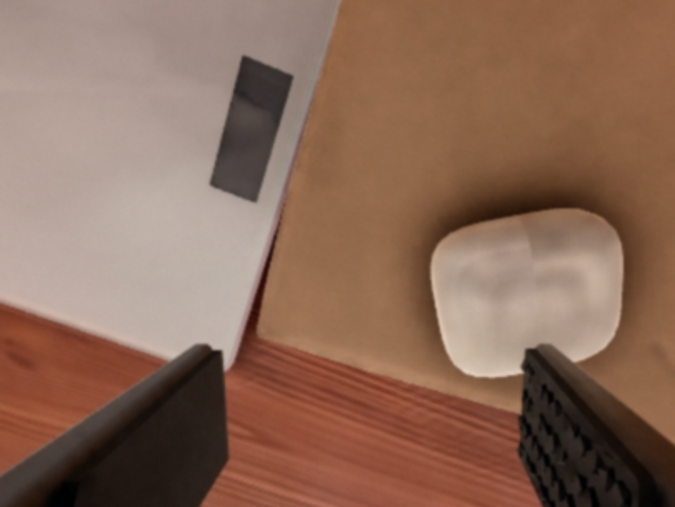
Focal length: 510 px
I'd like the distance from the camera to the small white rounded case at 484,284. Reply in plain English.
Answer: Somewhere near 12.4 cm.
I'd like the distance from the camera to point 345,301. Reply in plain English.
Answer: Somewhere near 15.6 cm.
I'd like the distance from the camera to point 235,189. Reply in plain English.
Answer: Somewhere near 24.9 cm.
